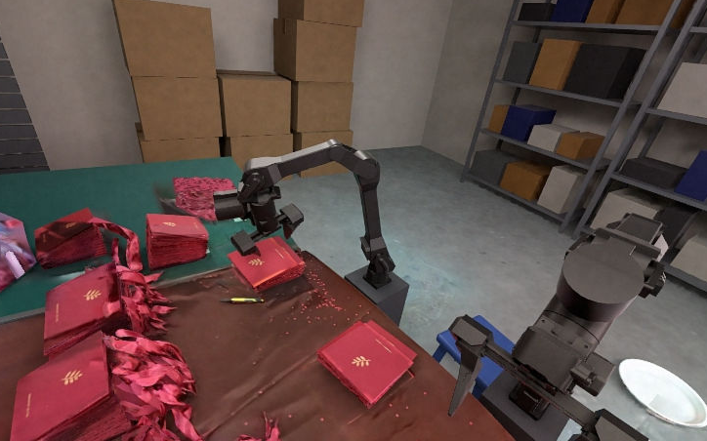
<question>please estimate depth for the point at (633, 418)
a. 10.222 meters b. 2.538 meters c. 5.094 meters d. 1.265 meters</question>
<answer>d.</answer>
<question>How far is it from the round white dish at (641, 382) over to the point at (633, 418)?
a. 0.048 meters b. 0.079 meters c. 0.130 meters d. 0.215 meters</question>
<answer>d.</answer>
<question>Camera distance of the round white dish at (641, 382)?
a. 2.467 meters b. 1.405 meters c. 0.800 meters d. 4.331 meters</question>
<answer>b.</answer>
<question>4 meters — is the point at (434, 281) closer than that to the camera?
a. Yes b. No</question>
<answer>a.</answer>
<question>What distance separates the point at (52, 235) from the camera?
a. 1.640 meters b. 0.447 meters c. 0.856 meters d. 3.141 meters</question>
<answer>c.</answer>
